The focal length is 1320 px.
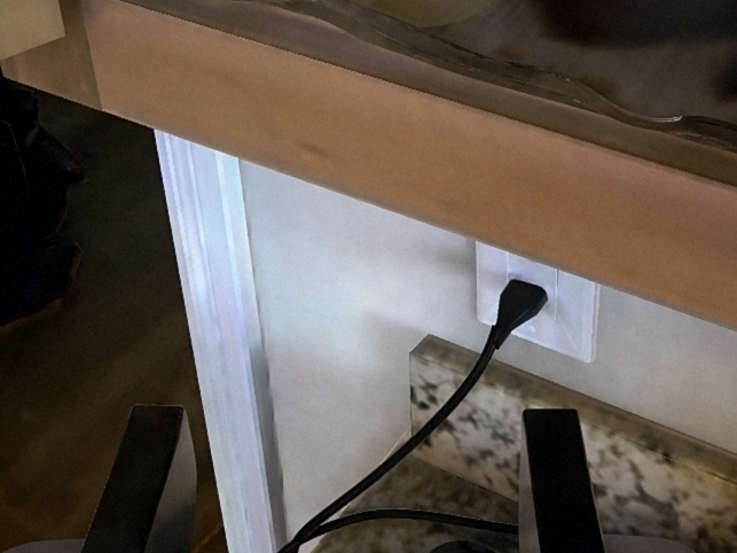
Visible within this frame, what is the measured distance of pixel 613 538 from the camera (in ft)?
0.497

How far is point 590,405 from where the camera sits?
81.5 centimetres

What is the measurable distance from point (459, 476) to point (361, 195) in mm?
573

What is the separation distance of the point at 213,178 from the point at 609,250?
1.871 ft

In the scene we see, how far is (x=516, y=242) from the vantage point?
336 mm

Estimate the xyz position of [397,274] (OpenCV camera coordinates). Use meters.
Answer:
(0.019, -0.001, 0.855)

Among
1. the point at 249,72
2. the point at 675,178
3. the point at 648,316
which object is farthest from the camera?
the point at 648,316

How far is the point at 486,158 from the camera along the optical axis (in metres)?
0.325

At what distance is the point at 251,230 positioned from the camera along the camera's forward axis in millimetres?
911

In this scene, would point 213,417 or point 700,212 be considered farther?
point 213,417

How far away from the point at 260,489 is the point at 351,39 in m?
0.765

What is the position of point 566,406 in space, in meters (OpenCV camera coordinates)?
(0.123, 0.081, 0.814)

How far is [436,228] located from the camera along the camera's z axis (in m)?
0.810

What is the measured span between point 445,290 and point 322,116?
0.497m

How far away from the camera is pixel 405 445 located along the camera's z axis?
2.665 ft

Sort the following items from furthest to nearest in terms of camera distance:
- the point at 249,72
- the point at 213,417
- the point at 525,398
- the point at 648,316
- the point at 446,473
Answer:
1. the point at 213,417
2. the point at 446,473
3. the point at 525,398
4. the point at 648,316
5. the point at 249,72

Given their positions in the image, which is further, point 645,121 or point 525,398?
point 525,398

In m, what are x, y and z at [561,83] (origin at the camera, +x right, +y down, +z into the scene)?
(0.046, -0.046, 0.312)

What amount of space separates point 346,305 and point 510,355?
0.126 m

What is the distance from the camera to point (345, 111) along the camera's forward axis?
1.122ft

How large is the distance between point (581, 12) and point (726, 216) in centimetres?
8.1

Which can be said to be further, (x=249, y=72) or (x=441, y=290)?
(x=441, y=290)

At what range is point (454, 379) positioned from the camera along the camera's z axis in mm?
844
